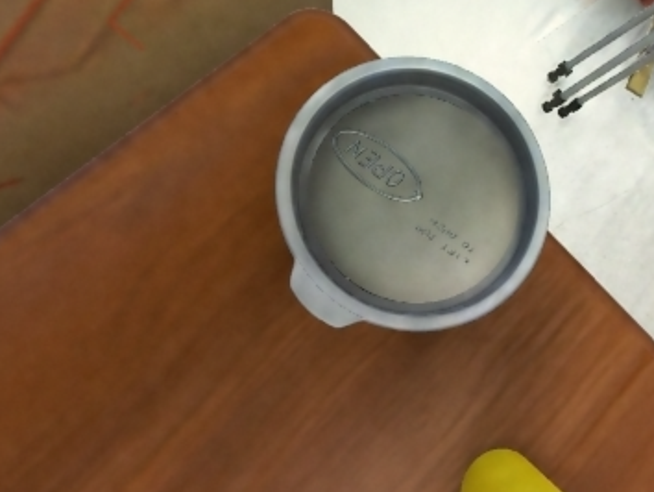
Relative to the camera, point (409, 219) sits at a depth of 9.6 cm.
The camera sees point (122, 23) at a depth of 16.3 cm.
Relative to the camera, point (4, 296) sits at a depth of 15.4 cm.
